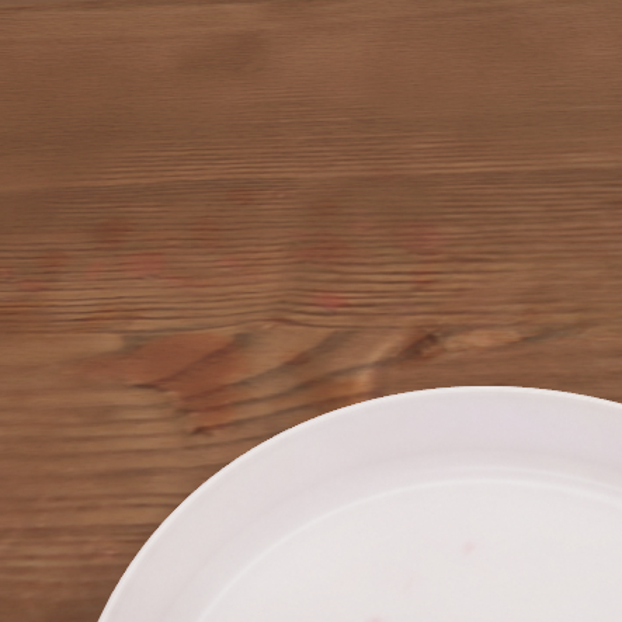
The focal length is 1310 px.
Along the viewing direction, how far away is the surface at x=263, y=535?
(A) 18.6 cm
(B) 11.6 cm
(C) 48.2 cm
(D) 30.0 cm
D
What is the distance between the camera and the surface at x=212, y=517?
(A) 55.5 cm
(B) 28.9 cm
(C) 106.5 cm
(D) 204.5 cm
B
am i right that the surface at x=480, y=416 is further from camera than the surface at x=306, y=24
(A) Yes
(B) No
B
how far between the surface at x=212, y=517 and the surface at x=190, y=91
(A) 27.9 cm
(B) 84.3 cm
(C) 48.5 cm
A
Estimate, in the real 3D scene, the distance from the surface at x=306, y=24 to the surface at x=278, y=567.
(A) 33.4 cm
(B) 106.7 cm
(C) 190.9 cm
(D) 59.7 cm
A
